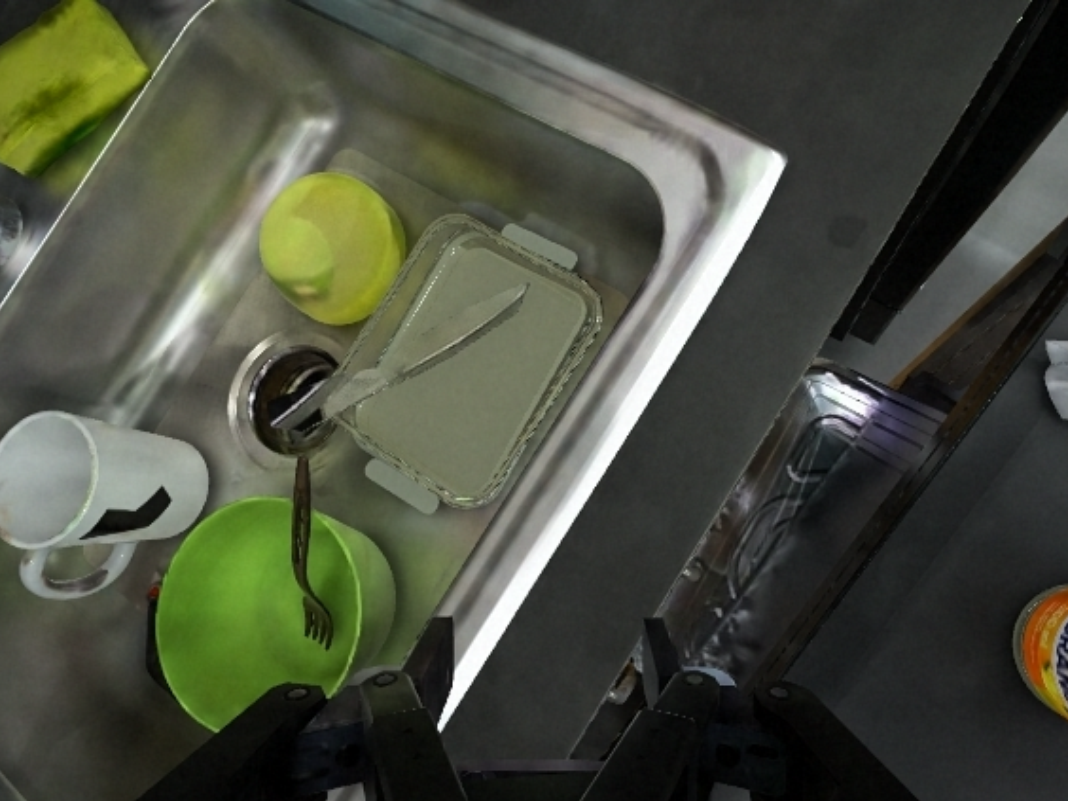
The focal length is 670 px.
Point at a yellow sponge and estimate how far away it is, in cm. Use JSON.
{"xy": [14, 110], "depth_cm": 42.3}
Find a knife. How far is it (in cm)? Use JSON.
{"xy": [430, 353], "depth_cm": 47.8}
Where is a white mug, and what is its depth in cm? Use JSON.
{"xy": [52, 453], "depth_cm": 47.7}
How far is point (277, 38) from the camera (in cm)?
48.0
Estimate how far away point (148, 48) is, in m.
0.444
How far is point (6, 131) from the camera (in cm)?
42.1
